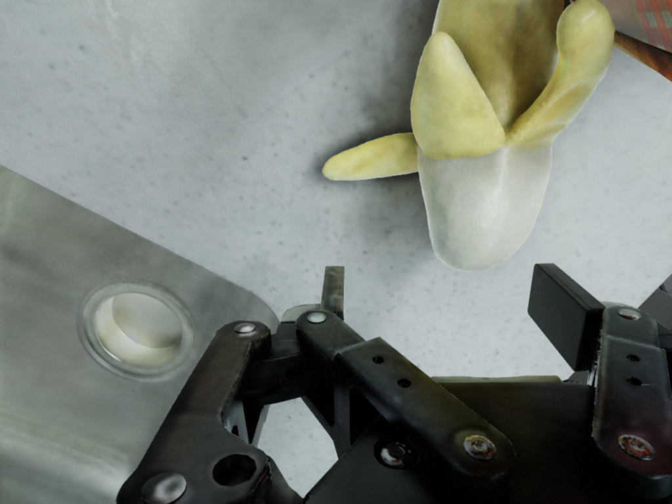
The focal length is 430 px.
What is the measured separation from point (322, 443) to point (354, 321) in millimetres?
95

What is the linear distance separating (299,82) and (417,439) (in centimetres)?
16.7

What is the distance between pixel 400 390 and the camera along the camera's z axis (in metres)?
0.083

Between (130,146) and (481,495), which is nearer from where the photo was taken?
(481,495)

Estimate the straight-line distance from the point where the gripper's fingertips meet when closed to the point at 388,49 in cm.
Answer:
10.4

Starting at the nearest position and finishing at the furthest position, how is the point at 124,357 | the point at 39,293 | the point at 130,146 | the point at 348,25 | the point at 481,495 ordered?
the point at 481,495 → the point at 348,25 → the point at 130,146 → the point at 39,293 → the point at 124,357

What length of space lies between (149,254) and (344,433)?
0.349 m

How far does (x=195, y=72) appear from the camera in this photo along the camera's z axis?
0.194m

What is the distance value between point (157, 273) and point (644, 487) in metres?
0.405

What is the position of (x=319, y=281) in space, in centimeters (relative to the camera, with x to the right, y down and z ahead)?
(-0.9, 1.6, 23.4)

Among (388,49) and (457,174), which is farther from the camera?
(388,49)

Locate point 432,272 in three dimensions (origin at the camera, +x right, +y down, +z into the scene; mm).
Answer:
(52, 11, 231)

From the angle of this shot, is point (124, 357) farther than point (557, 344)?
Yes

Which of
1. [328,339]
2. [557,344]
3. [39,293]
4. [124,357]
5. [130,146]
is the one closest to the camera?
[328,339]

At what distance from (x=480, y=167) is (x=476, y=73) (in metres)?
0.032

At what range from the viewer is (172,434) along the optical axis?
7.8 centimetres

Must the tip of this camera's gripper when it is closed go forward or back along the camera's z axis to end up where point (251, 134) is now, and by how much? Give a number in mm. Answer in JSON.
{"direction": "forward", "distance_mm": 34}

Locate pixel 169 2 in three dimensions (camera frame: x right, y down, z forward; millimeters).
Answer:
(-72, -107, 183)

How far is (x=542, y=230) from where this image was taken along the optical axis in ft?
0.725

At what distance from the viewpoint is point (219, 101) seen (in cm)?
19.9

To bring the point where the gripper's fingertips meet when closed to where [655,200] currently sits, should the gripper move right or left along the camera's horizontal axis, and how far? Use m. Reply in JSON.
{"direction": "right", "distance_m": 0.122}

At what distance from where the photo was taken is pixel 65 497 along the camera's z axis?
1.514 feet

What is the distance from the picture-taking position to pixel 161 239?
0.739ft

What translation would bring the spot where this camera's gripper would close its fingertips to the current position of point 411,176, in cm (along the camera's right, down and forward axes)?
(-0.1, -4.9, 4.1)

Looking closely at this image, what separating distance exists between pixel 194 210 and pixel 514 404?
0.587ft

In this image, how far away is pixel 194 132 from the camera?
0.670 feet

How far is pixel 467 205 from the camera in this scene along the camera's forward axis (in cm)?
15.9
